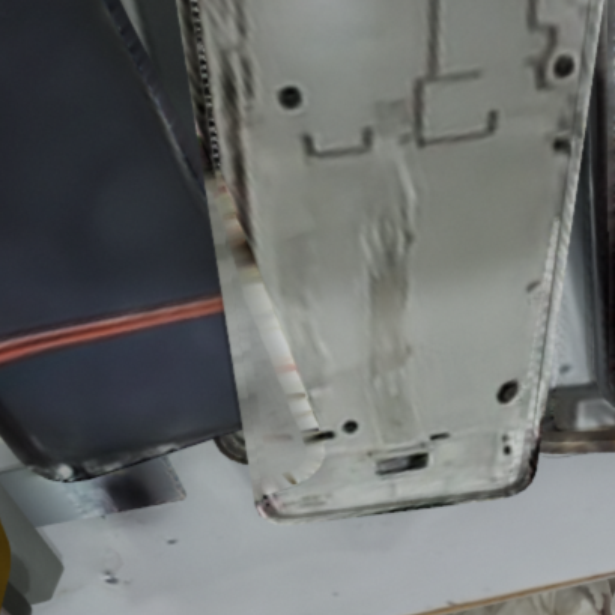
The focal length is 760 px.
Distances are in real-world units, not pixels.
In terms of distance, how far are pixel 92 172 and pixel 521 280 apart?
0.089 m

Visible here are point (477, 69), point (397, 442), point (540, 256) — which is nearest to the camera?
point (477, 69)

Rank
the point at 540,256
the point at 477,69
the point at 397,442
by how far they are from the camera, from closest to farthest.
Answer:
the point at 477,69 < the point at 540,256 < the point at 397,442

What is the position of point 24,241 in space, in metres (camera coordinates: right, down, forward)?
(-0.057, -0.013, 0.158)

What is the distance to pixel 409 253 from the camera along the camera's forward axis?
15.4cm

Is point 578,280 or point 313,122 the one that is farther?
point 578,280

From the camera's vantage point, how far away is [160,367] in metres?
0.174

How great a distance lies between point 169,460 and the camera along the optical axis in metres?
0.216

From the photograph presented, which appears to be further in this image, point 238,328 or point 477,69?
point 238,328

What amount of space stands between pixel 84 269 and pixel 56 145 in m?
0.027

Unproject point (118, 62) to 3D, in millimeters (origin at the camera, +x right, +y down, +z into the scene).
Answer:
(-33, -43, 137)

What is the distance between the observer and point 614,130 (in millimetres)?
150

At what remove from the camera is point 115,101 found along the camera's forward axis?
0.141 meters

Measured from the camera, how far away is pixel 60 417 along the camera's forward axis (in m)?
0.184

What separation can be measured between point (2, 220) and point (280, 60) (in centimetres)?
6.6

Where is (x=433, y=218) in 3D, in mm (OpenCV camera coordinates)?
(25, -18, 150)

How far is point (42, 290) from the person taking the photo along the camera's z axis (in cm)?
16.5

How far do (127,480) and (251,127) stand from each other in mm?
122

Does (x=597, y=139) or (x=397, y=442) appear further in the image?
(x=397, y=442)

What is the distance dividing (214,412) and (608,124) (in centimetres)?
10.8

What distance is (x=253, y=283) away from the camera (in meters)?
0.155

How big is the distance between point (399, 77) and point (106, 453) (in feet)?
0.379

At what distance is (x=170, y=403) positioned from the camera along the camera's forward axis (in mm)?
180
